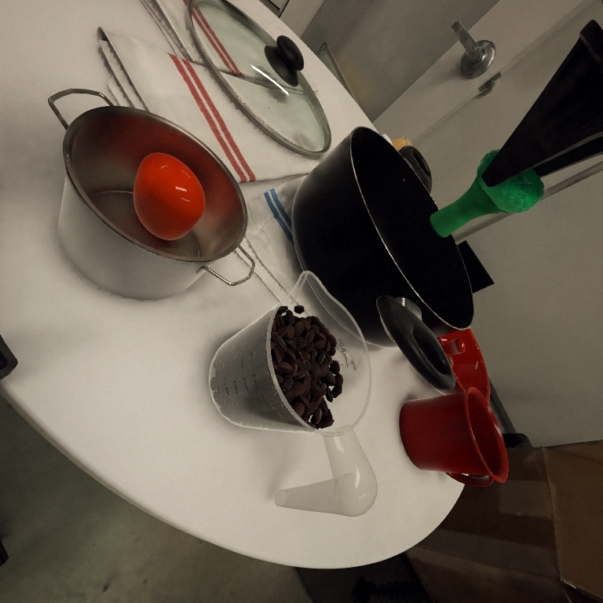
When the black pot at 407,288 and the metal container at 107,229 are compared by distance to the camera, the closer is the metal container.
Seen from the camera, of the clear measuring cup at 263,405 and the spot at pixel 420,282 the further one is the spot at pixel 420,282.
Out of the glass lid at 236,36 and the red mug at 449,447, the one further from the camera is the glass lid.
Comparing the orange red toy vegetable at 160,211 with the green toy broccoli at 449,217, the nearer to the camera is the orange red toy vegetable.
The estimated depth of the spot at pixel 7,60 from the camera is 17.6cm.
In this photo, of the spot at pixel 2,173 and the spot at pixel 483,576, the one closer to the camera is the spot at pixel 2,173.
The spot at pixel 531,378 has a depth from the camera of 100.6cm.
